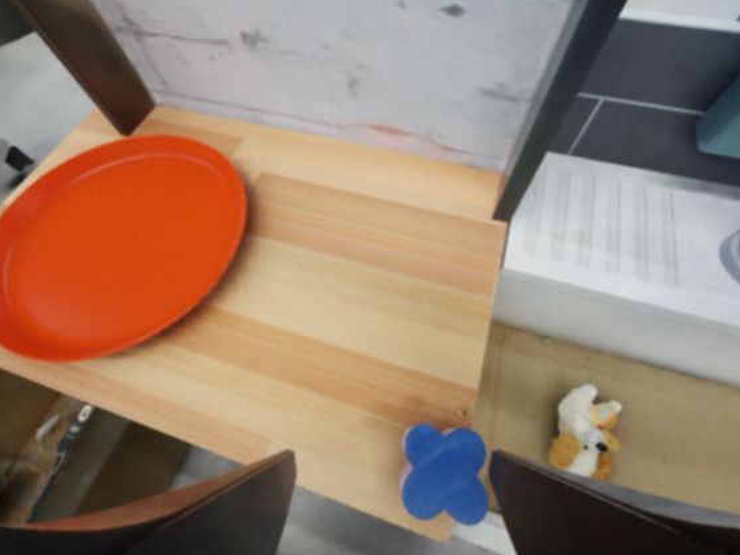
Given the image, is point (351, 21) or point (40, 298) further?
point (40, 298)

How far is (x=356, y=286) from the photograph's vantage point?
0.746ft

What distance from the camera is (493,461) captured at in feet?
0.351

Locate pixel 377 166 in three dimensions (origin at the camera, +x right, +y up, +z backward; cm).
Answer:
(0.7, 9.2, -27.2)

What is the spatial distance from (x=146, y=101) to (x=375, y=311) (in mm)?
296

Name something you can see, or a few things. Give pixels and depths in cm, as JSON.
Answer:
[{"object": "blue block", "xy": [453, 461], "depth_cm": 14.6}, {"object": "red plate", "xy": [173, 205], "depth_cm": 26.1}]

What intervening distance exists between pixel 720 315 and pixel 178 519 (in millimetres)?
293

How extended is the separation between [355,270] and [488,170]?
136 mm

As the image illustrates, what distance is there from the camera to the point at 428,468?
0.145 m

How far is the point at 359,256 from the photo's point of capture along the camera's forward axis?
23.7 cm

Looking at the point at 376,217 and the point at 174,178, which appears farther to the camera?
the point at 174,178

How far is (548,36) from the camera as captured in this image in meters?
0.173

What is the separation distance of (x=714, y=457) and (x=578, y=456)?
0.124 metres

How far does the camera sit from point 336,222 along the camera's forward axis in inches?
9.87

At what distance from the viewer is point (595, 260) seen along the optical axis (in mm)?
226

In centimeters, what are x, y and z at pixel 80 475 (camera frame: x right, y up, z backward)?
(-37.4, -25.6, -44.3)

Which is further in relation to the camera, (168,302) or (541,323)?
(541,323)

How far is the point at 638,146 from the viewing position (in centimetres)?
24.1
